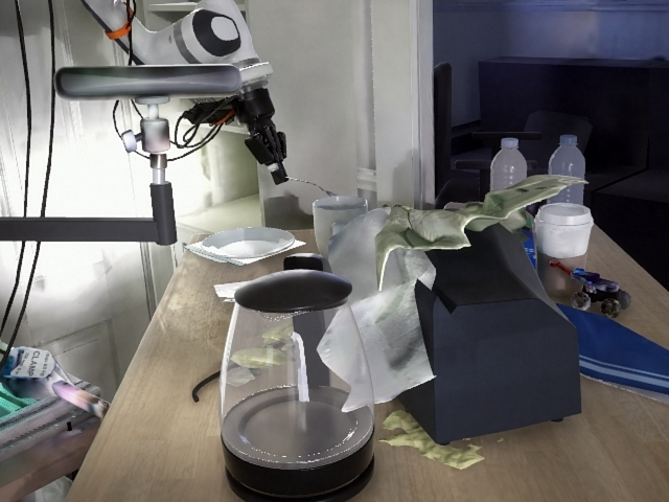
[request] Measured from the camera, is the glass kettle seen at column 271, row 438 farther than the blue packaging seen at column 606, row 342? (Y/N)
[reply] N
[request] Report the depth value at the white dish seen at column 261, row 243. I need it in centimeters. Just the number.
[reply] 154.0
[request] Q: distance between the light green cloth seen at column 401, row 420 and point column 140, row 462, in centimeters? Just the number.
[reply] 28.9
